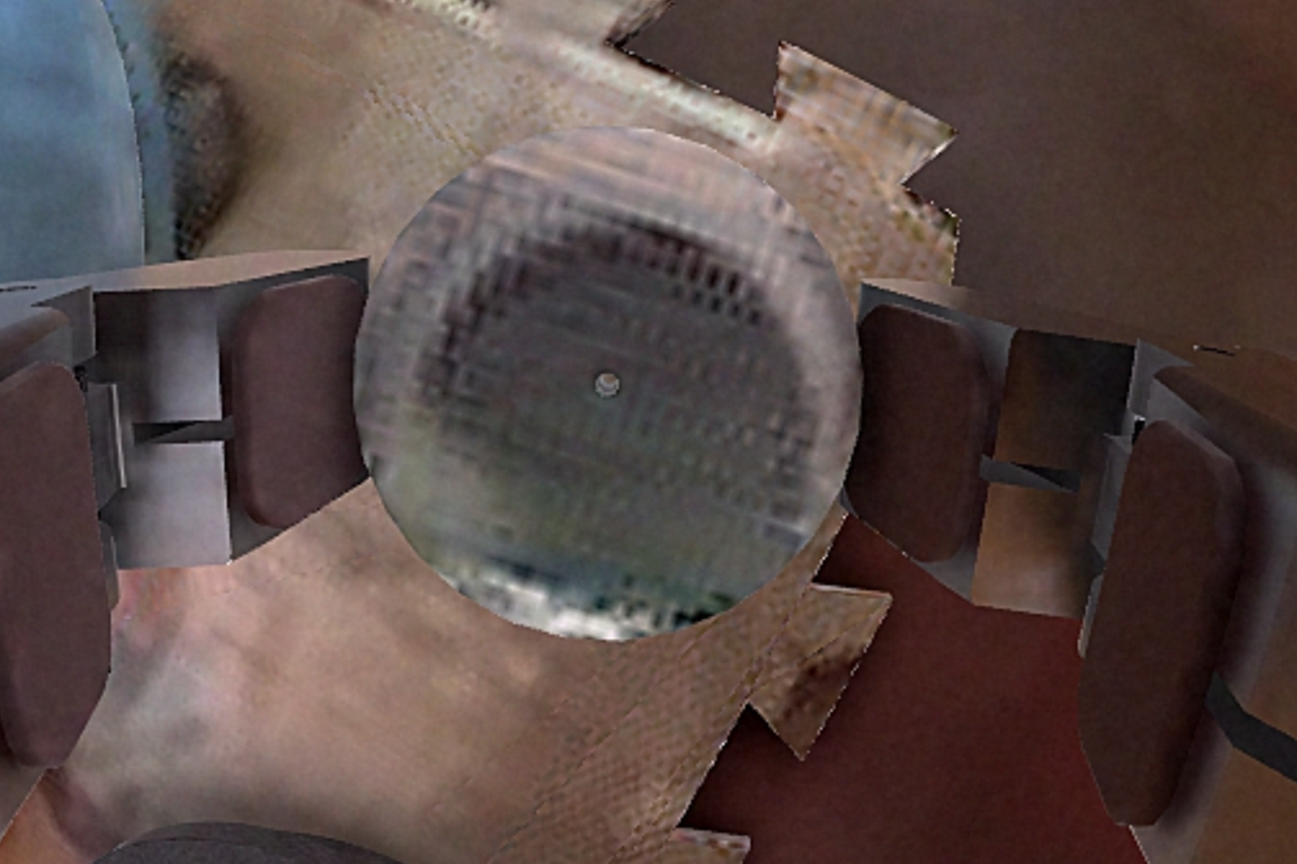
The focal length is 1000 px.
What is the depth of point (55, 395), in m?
0.069
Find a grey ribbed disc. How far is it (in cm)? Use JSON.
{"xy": [712, 290], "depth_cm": 12.6}
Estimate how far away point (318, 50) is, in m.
0.215
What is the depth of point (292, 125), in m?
0.217
